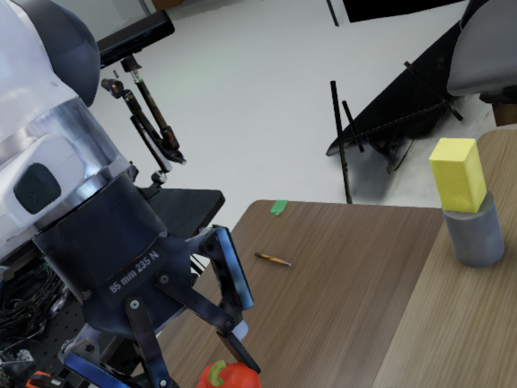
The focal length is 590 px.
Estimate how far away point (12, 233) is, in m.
0.302
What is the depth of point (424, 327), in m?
0.515
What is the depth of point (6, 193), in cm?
30.1
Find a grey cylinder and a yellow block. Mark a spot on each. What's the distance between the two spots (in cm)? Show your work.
Grey cylinder: at (475, 233), depth ≈ 51.2 cm
Yellow block: at (461, 196), depth ≈ 50.1 cm
Difference across the image ≈ 3.6 cm
Depth difference = 51.2 - 50.1 = 1.1 cm
Total distance = sqrt(difference across the image^2 + depth difference^2) = sqrt(3.6^2 + 1.1^2) = 3.8 cm
